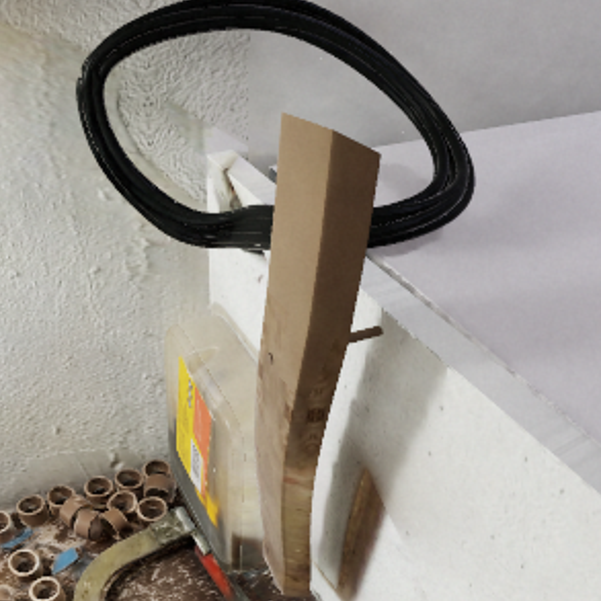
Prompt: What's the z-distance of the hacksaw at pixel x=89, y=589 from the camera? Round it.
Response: I'd say 36 cm.

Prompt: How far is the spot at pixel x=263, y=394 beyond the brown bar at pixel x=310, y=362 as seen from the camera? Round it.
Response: That's about 4 cm.

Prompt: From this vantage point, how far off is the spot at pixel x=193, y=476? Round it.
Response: The spot at pixel x=193, y=476 sits about 38 cm away.

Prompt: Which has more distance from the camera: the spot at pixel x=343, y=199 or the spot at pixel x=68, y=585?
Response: Looks like the spot at pixel x=68, y=585.

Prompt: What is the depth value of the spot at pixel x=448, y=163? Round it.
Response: The spot at pixel x=448, y=163 sits about 29 cm away.

